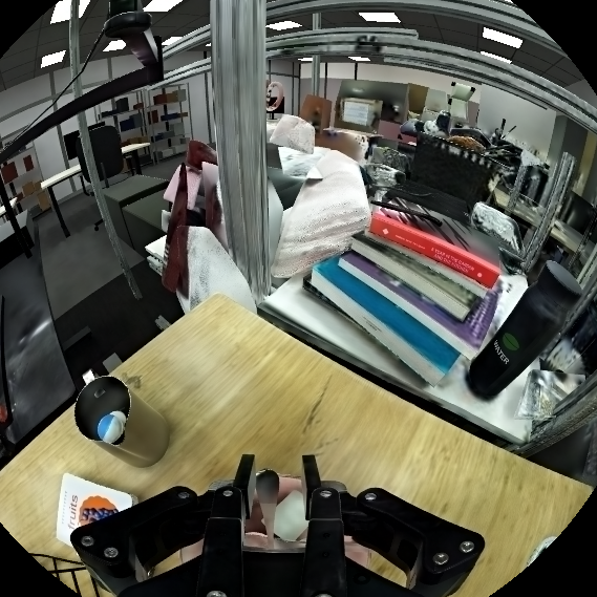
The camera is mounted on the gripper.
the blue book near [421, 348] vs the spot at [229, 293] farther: The spot at [229, 293]
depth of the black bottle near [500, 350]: 27.8 centimetres
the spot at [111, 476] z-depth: 17.7 centimetres
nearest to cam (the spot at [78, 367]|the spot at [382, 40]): The spot at [382, 40]
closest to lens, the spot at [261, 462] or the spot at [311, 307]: The spot at [261, 462]
